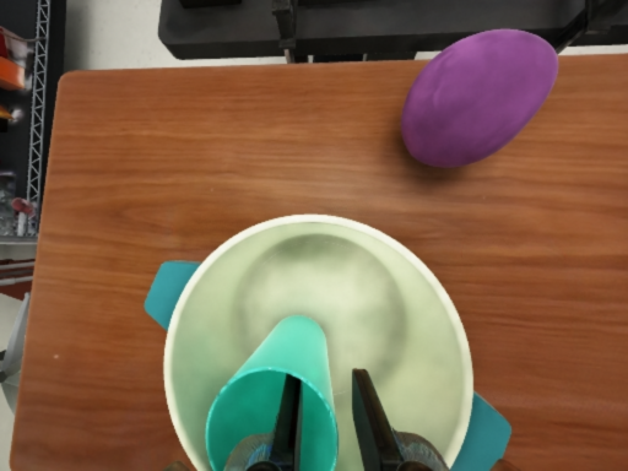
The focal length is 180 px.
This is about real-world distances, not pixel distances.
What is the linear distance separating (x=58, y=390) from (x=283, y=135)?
269 millimetres

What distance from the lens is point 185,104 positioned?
0.150 meters

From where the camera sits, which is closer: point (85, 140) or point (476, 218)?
point (476, 218)

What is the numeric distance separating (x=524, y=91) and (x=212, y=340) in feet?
0.638

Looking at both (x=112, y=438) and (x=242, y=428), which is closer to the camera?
(x=242, y=428)

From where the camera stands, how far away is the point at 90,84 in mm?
159

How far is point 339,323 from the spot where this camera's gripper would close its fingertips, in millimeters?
46

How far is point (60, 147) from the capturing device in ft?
0.517

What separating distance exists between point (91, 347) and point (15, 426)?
0.294 ft

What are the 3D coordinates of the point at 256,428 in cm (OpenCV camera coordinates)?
(-2.6, 9.0, 8.5)

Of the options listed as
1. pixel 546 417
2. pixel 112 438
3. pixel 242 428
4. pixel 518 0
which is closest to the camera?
pixel 242 428

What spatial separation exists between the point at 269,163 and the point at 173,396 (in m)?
0.142

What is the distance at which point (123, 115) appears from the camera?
15.4 cm

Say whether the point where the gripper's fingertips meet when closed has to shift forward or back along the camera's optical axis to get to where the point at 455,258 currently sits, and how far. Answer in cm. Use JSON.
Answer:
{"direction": "forward", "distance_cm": 4.2}

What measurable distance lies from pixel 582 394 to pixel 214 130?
313 mm

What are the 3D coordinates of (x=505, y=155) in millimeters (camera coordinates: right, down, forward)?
(134, -56, 128)

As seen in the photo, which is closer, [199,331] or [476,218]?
[199,331]

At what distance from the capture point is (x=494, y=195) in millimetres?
127

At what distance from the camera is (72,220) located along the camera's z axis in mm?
153

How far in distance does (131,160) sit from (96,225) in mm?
61

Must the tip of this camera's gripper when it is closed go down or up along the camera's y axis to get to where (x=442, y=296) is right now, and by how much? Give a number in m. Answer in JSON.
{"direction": "up", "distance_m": 0.048}

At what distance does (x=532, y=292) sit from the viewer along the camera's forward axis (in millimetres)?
122

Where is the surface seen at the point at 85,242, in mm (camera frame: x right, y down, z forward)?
(-188, 6, 151)

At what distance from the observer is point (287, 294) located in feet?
0.432

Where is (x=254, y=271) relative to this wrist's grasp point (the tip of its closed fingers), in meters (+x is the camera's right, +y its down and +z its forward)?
(-0.049, -0.045, 0.048)

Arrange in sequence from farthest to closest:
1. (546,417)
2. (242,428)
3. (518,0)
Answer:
(518,0) > (546,417) > (242,428)

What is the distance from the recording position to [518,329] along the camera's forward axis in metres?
0.121
